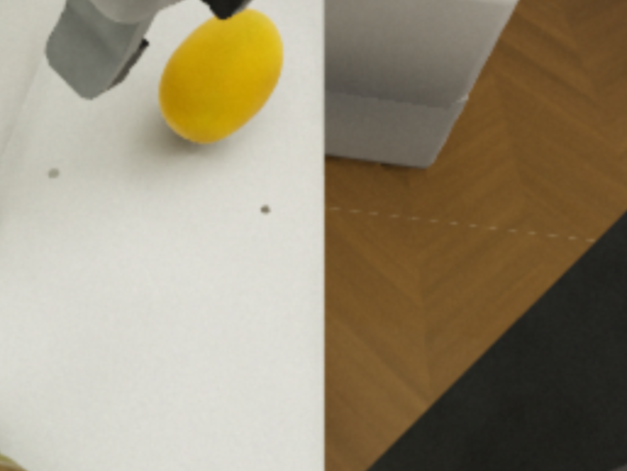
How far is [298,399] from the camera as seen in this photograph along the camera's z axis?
0.285 metres

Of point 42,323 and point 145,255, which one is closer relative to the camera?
point 42,323

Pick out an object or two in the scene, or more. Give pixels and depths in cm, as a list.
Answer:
- yellow fruit [213, 76]: 34.1 cm

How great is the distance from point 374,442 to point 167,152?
119.0 cm

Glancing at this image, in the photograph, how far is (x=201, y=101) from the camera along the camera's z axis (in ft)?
1.109

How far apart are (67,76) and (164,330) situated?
0.163 meters

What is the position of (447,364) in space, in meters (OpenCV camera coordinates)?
(0.339, 0.340, 1.600)

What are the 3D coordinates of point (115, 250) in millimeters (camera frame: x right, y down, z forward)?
(-108, 8, 315)

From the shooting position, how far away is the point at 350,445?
54.55 inches

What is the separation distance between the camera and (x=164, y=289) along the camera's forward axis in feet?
1.007

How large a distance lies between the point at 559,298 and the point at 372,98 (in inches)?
55.32

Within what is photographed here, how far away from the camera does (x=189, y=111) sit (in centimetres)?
33.8

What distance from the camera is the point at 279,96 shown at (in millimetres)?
429

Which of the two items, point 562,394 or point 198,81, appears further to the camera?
point 562,394

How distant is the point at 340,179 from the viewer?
6.417 ft

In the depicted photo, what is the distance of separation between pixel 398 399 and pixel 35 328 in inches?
52.08

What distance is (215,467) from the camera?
0.253 m

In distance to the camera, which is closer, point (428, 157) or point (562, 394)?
point (562, 394)
